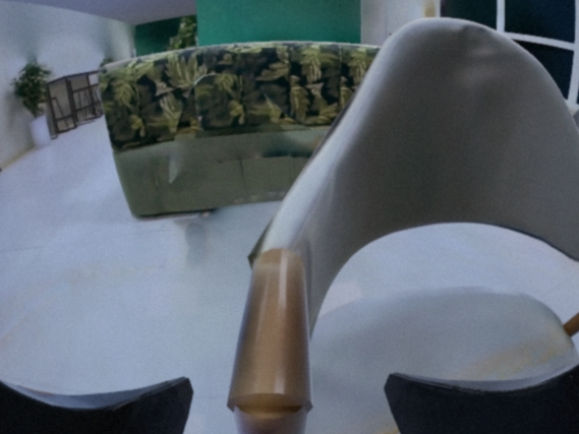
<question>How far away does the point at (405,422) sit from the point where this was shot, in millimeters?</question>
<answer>83 millimeters</answer>
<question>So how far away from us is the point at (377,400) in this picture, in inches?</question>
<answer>9.9 inches</answer>
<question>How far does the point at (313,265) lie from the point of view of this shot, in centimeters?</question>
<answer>20.5 centimeters</answer>
